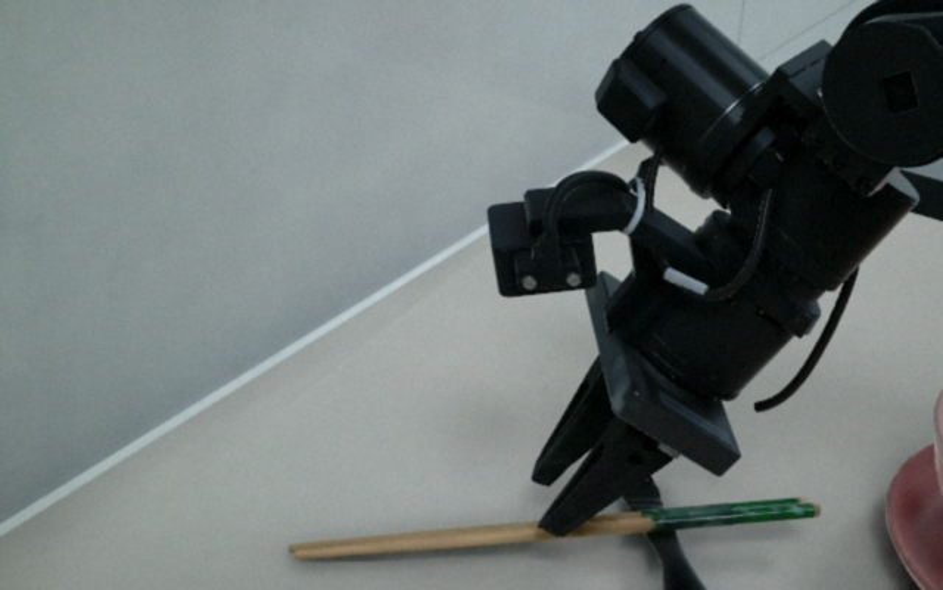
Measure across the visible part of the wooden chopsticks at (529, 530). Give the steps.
Real size ≈ 23.9 cm
Edge pixels: (288, 551), (820, 506)
Size in the image = sqrt((820 - 288)^2 + (551 - 506)^2) = 534 px
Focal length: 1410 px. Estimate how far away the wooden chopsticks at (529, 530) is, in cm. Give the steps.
Distance = focal length * real size / size in the image = 1410 * 23.9 / 534 = 63.1 cm
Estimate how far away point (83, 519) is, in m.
0.657
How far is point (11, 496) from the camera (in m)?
0.652
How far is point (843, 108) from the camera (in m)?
0.502
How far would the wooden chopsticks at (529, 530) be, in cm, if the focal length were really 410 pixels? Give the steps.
Distance = focal length * real size / size in the image = 410 * 23.9 / 534 = 18.4 cm
